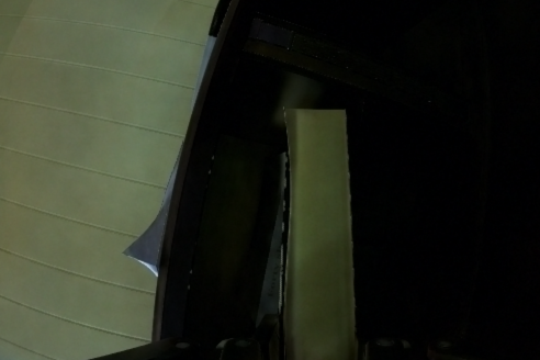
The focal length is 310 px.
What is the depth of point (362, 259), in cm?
43.7
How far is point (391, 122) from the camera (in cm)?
28.8
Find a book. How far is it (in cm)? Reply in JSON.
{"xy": [330, 291], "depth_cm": 11.3}
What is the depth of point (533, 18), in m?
0.218
